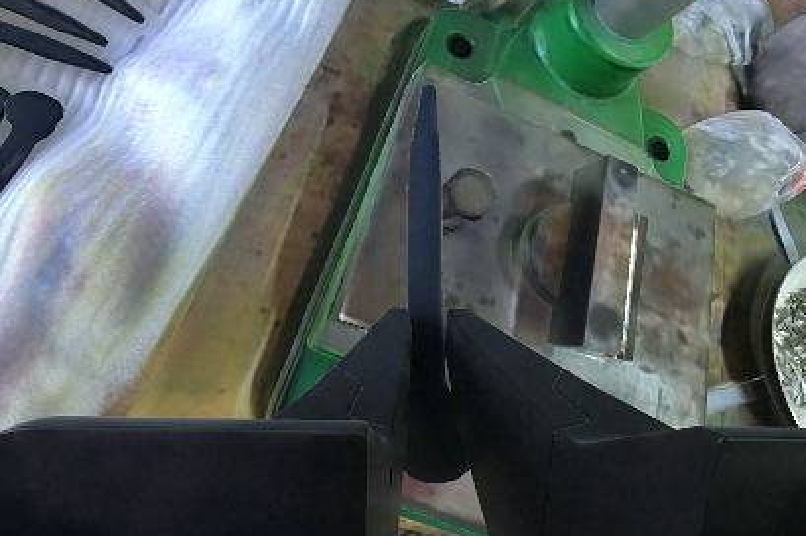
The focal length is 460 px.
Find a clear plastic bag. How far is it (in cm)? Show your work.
Pixel: (741, 166)
Edge pixels: (731, 112), (760, 212)
Apparent span = √((760 - 731)² + (212 - 112)²) = 104 px
Real span ≈ 6.0 cm
Depth = focal length × real span / apparent span = 460 × 6.0 / 104 = 26.5 cm
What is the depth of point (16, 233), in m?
0.150
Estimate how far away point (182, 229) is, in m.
0.152
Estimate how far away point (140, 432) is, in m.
0.031
